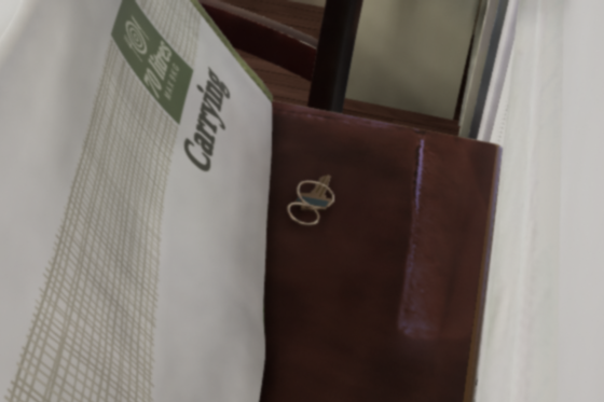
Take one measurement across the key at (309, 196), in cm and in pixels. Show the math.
True size ≈ 2.5 cm
Opposite edges: (296, 190), (329, 206)
Size in the image = √((329 - 296)² + (206 - 190)²) = 37 px
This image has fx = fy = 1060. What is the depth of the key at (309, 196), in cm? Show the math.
Distance = focal length · true size / size in the image = 1060 · 2.5 / 37 = 71.6 cm
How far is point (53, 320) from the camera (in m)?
0.418
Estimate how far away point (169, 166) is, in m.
0.617
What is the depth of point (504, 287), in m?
0.422
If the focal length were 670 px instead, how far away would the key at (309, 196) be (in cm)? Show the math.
Distance = focal length · true size / size in the image = 670 · 2.5 / 37 = 45.3 cm
